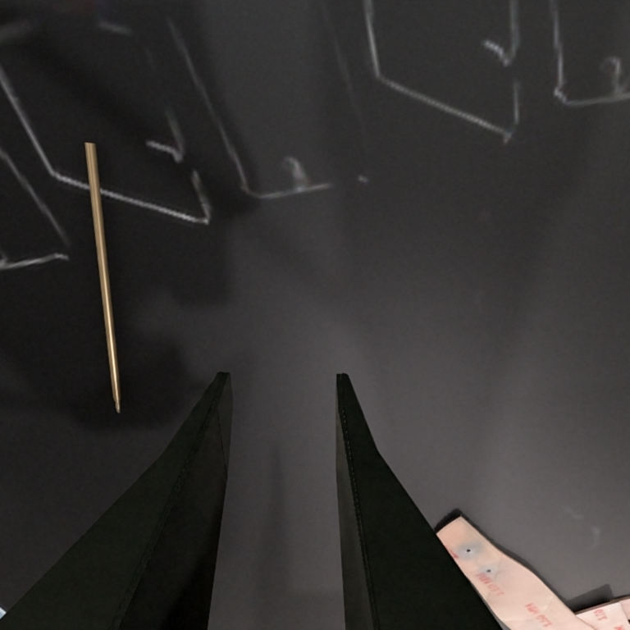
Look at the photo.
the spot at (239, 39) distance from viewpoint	11 cm
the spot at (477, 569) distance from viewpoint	23 cm
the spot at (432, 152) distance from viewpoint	13 cm
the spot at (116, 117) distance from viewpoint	12 cm
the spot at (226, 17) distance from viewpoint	11 cm
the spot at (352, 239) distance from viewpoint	14 cm
